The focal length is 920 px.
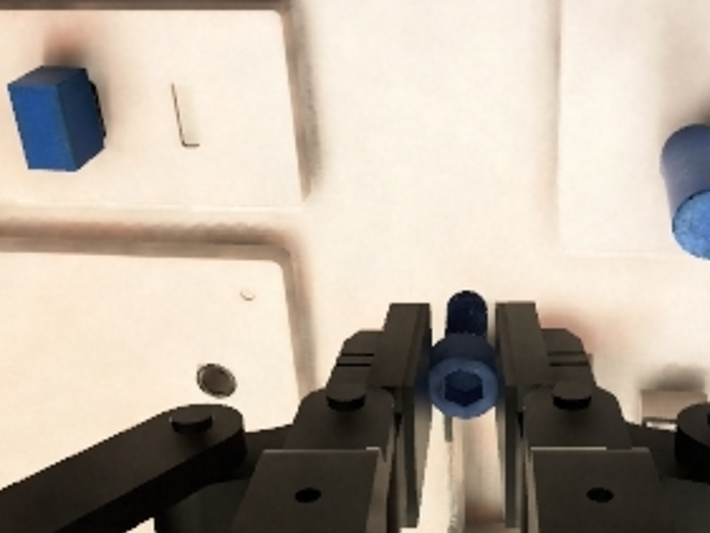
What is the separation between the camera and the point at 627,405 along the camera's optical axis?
9.96 inches

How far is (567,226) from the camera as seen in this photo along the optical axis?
217 mm

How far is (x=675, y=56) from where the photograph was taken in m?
0.19

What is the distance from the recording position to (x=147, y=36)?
0.22 meters

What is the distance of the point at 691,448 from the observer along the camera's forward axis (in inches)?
4.08

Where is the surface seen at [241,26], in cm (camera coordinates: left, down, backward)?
(2.6, -5.6, -21.7)

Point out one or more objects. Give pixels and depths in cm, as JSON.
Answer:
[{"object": "small blue bolt", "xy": [463, 385], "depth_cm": 15.8}, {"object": "blue rectangular block", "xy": [46, 104], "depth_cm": 22.0}]

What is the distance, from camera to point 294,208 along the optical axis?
23.7 cm

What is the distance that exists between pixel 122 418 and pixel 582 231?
0.493 ft

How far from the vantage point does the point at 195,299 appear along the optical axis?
0.844ft

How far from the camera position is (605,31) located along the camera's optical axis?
7.61 inches

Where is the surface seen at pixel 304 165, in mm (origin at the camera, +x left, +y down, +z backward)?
(12, -26, -236)

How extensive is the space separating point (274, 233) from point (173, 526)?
0.14m

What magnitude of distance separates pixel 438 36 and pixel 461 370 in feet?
0.31
